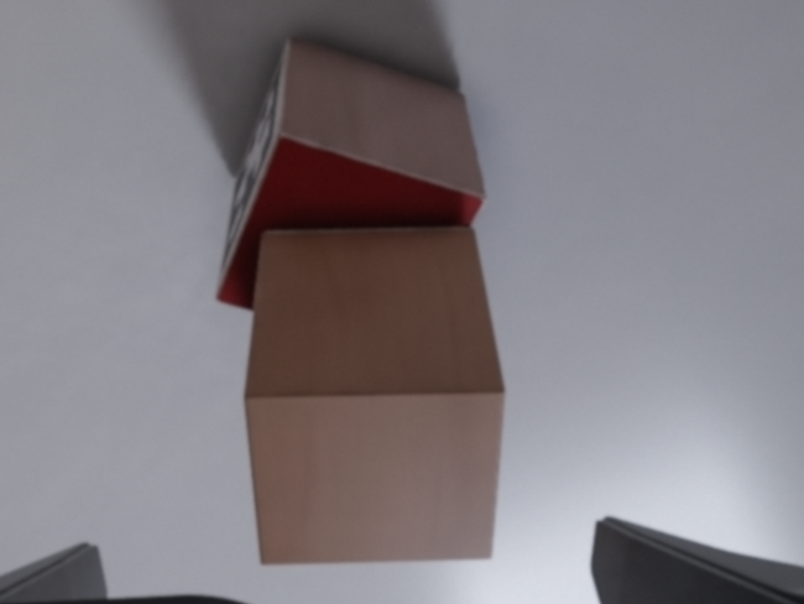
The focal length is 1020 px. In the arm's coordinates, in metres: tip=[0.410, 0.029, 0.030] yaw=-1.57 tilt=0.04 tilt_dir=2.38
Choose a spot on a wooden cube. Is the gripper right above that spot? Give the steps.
Wooden cube: at (345, 358)
Where the gripper would land: (348, 513)
Offset right in the image ≈ 0.000 m
Offset up in the image ≈ 0.026 m
Image right, in the arm's axes = (cos(yaw), sin(yaw)) = (cos(-1.57), sin(-1.57)) = (0.001, -1.000)
Image up, in the arm's axes = (-sin(yaw), cos(yaw)) = (1.000, 0.001)
Move = offset right × image right + offset up × image up = 0.000 × (0.001, -1.000) + 0.026 × (1.000, 0.001) = (0.026, 0.000) m
New position = tip + move = (0.410, 0.029) + (0.026, 0.000) = (0.436, 0.029) m
Distance to move = √(0.026² + 0.000²) = 0.026 m
Lined up (within 0.02 m)? 0.026 ≥ 0.02, so no
